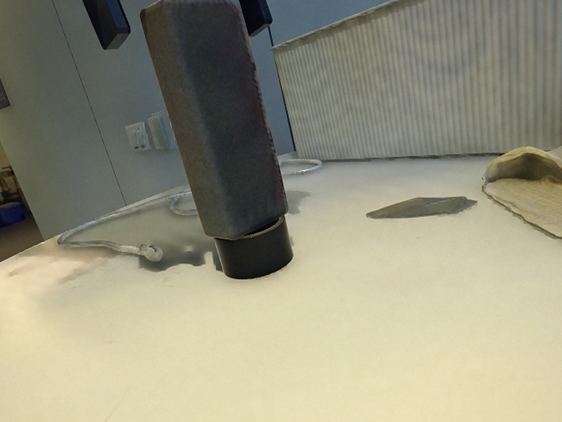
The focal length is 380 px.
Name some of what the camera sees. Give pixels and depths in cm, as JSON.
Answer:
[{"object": "tape roll", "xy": [273, 248], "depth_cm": 21.9}, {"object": "white cord", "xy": [152, 251], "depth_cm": 26.8}, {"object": "dark grey eraser block", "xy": [226, 104], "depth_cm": 20.2}]

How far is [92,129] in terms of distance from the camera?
1.685m

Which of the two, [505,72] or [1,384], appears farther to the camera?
[505,72]

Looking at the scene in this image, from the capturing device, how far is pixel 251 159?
0.215 m

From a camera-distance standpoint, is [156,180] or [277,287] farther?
[156,180]

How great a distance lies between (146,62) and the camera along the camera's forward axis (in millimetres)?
1343

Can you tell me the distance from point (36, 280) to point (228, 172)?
0.212 meters

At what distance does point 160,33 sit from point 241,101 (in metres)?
0.051

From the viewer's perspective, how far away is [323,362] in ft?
0.463

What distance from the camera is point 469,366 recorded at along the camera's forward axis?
0.409 feet

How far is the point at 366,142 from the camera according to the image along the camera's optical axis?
45.4 centimetres

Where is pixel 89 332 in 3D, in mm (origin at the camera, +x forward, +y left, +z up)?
(202, 103, -65)

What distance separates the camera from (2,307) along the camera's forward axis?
0.264 meters

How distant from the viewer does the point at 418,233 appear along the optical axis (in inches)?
9.15

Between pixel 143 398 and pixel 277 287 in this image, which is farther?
pixel 277 287

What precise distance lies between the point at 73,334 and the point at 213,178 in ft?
0.373

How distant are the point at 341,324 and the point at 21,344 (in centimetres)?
17.6

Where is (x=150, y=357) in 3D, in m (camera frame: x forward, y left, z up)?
(0.168, 0.058, -0.065)
